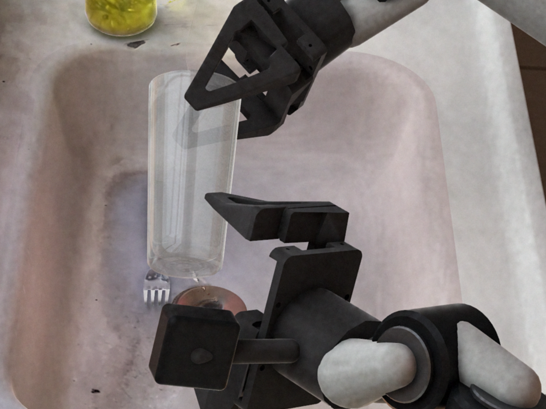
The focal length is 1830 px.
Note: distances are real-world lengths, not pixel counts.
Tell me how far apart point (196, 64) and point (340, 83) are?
12.6 centimetres

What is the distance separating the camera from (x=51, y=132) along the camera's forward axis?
1.517 meters

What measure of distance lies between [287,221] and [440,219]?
375mm

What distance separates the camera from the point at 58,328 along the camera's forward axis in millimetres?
1423

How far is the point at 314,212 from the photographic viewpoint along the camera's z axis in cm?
107.8

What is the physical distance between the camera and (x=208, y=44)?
158.8cm

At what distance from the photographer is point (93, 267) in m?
1.496

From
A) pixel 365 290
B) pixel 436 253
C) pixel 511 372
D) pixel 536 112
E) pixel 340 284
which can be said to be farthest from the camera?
pixel 536 112

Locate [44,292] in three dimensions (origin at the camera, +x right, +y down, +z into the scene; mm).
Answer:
(-177, 68, 1419)

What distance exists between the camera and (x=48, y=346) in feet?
4.583

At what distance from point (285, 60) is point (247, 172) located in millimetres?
317

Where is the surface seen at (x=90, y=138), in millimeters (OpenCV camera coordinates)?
(-159, -58, 1600)

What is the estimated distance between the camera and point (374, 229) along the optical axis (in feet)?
5.083

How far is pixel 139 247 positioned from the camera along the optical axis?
152.2cm

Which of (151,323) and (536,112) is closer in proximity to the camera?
(151,323)

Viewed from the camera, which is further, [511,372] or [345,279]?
[345,279]

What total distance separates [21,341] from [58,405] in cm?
7.2
